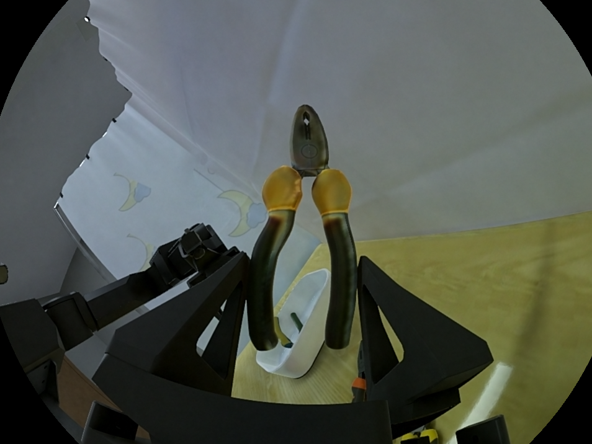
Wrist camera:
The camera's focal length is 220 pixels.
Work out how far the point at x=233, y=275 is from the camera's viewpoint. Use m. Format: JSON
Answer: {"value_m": 0.089}
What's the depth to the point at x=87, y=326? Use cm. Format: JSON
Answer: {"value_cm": 28.5}
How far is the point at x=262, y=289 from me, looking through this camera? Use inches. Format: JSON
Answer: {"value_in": 4.1}
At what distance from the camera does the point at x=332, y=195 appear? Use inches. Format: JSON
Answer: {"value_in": 4.4}
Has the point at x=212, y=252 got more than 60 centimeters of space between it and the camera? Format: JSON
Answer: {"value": false}
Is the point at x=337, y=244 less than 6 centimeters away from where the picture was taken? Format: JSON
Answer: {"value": false}
